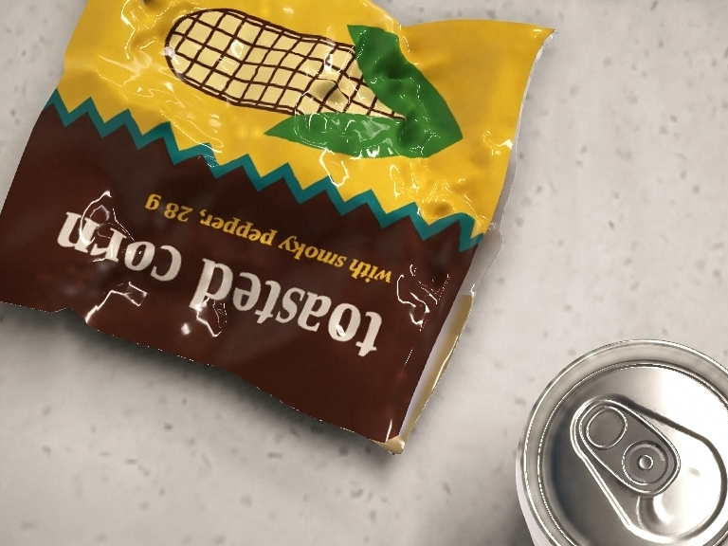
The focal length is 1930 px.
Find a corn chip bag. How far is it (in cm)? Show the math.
Location: (145, 196)
Opposite edges: (58, 82), (499, 251)
Apparent span = sqrt((499 - 58)**2 + (251 - 82)**2) = 472 px
Real span ~ 13.0 cm
Depth = focal length * real span / apparent span = 1930 * 13.0 / 472 = 53.2 cm
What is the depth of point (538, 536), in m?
0.422
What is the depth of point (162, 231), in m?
0.525
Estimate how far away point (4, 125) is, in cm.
55.7
